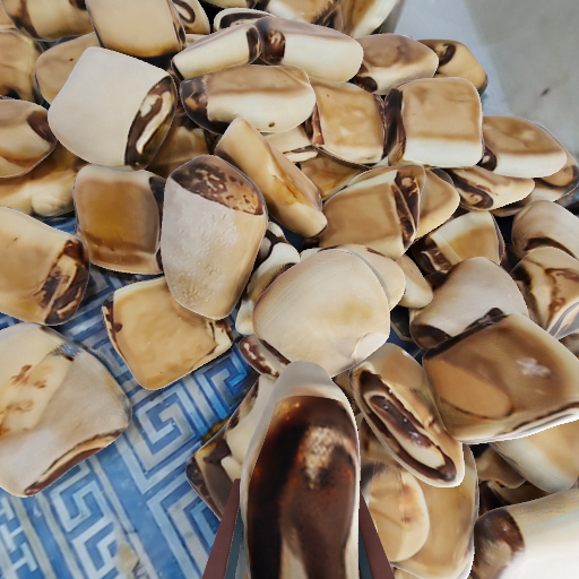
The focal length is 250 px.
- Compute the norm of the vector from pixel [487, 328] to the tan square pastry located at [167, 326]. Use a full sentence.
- From pixel [487, 328] to the tan square pastry located at [167, 326] it is 312 millimeters.
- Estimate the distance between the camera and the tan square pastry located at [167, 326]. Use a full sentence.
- The estimated depth of the tan square pastry located at [167, 326] from the camera is 254 millimeters.
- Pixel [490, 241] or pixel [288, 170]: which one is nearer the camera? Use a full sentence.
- Comparing pixel [490, 241] with pixel [288, 170], the nearer to the camera is pixel [288, 170].
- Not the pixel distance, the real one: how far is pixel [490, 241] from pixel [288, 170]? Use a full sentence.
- The distance separating pixel [490, 241] and pixel [288, 170] is roughly 269 millimeters.
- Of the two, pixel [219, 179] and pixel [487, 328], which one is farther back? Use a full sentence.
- Of pixel [219, 179] and pixel [487, 328], the more remote from the camera is pixel [487, 328].
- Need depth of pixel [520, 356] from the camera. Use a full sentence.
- By my estimate, pixel [520, 356] is 206 millimeters from the camera.
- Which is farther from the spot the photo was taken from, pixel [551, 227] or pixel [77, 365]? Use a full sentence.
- Seen from the camera, of pixel [551, 227] and pixel [77, 365] the further one is pixel [551, 227].
